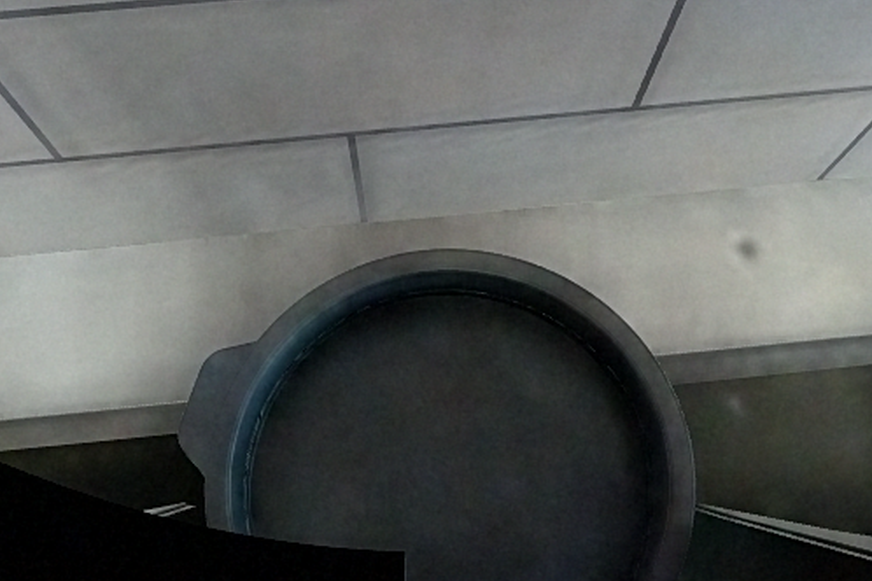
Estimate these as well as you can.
How far ahead of your fingertips is the spot at (753, 480), counting only the way the gripper faces?
Only counting the approach direction, the spot at (753, 480) is forward of the fingertip plane by 27 millimetres.
State the distance between the gripper fingertips and the spot at (871, 23).
The spot at (871, 23) is located 101 millimetres from the end effector's fingertips.
aligned with the spot at (753, 480) within 33 millimetres? (Y/N)
N
